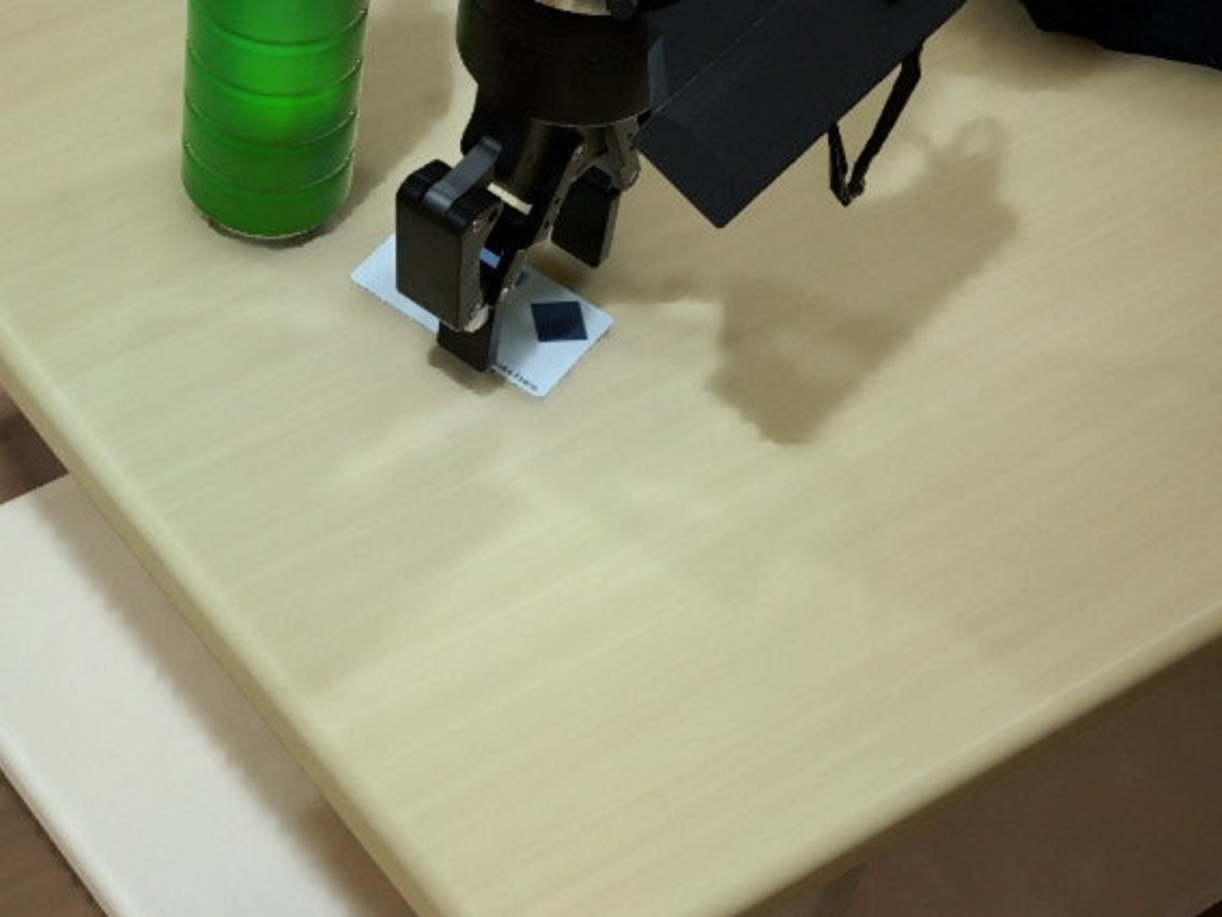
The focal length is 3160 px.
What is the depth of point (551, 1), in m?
0.948
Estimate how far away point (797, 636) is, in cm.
104.9
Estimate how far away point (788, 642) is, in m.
1.047
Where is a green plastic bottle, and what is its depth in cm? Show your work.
Pixel: (297, 93)
Edge pixels: (183, 113), (356, 121)
Size in pixels = sqrt((356 - 183)^2 + (121 - 113)^2) = 173 px
True size: about 6.1 cm
Depth = focal length * true size / size in pixels = 3160 * 6.1 / 173 = 111.4 cm
